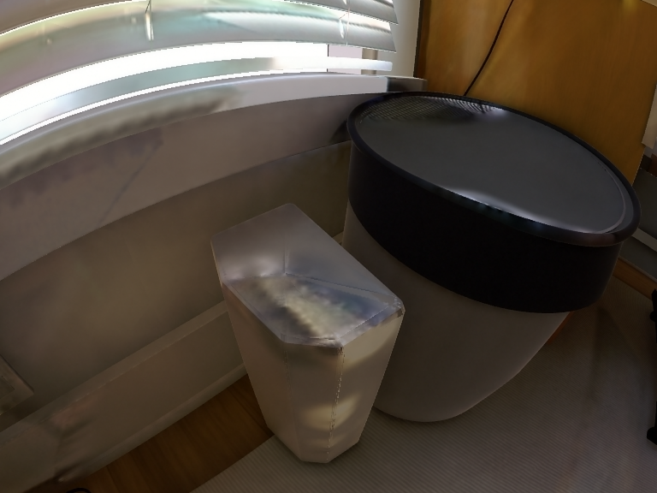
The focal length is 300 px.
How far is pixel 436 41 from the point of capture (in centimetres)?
46.3

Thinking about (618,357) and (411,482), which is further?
(618,357)

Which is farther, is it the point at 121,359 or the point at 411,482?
the point at 411,482

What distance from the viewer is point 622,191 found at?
0.803 ft

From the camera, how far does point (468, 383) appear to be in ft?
1.063

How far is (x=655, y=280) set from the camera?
755mm

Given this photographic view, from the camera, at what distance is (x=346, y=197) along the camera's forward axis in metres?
0.575

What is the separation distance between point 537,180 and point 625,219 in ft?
0.391

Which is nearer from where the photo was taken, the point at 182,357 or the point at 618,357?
the point at 182,357

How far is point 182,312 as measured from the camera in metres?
0.393

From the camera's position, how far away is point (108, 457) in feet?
1.058

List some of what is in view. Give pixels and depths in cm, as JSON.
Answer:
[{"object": "whitish container", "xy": [303, 345], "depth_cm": 19.0}]

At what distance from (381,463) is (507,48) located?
2.371 ft

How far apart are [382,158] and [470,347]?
215 mm

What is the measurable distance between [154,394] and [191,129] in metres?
0.388

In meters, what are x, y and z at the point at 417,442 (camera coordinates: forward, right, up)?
(0.415, 0.148, -0.328)

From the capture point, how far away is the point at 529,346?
283 mm

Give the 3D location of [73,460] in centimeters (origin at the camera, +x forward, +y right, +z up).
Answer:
(27.5, -41.5, -35.0)
